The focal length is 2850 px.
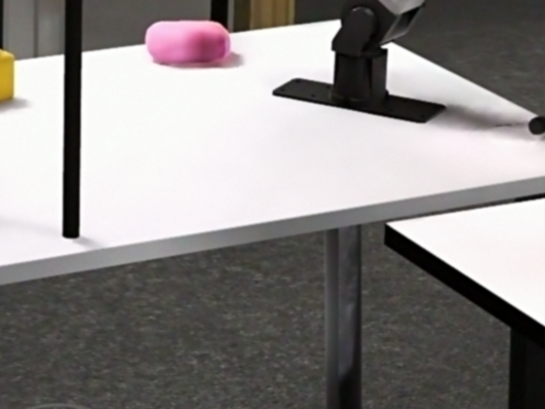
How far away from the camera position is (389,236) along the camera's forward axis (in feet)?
9.89

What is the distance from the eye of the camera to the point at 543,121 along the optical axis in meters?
3.23

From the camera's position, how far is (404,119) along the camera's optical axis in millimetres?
3283

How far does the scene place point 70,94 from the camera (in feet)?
9.29

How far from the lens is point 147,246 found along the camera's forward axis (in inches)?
113.62

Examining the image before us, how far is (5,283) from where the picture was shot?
2815 mm

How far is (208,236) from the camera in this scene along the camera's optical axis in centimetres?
292.1

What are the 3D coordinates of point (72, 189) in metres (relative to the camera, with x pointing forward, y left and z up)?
(2.865, 0.201, 0.015)

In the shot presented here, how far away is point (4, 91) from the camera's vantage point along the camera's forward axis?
3287 mm

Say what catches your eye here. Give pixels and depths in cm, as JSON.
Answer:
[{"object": "pink rounded block", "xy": [211, 46], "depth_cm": 344.6}]
